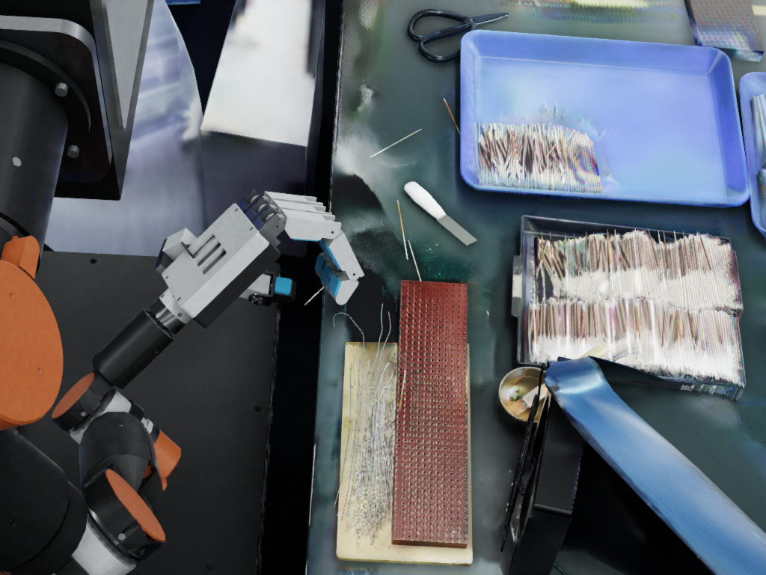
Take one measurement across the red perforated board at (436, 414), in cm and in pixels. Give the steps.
Actual size ~ 7.6 cm
Edge pixels: (396, 413), (467, 415)
Size in the image = sqrt((467 - 396)**2 + (415 - 413)**2) = 71 px
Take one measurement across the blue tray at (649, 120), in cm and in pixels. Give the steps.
Actual size ~ 35.6 cm
Edge pixels: (460, 108), (741, 128)
Size in the image = sqrt((741 - 460)**2 + (128 - 108)**2) = 282 px
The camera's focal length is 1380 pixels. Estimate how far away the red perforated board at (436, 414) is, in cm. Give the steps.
Depth = focal length * actual size / size in the image = 1380 * 7.6 / 71 = 147.7 cm
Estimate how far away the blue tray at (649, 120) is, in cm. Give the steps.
Depth = focal length * actual size / size in the image = 1380 * 35.6 / 282 = 174.2 cm
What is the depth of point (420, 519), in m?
1.409
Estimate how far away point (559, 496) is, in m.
1.272
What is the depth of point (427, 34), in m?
1.844
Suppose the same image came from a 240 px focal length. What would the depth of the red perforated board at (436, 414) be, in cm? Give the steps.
Depth = focal length * actual size / size in the image = 240 * 7.6 / 71 = 25.7 cm
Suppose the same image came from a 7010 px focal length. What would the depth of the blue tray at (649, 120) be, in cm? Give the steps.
Depth = focal length * actual size / size in the image = 7010 * 35.6 / 282 = 885.0 cm
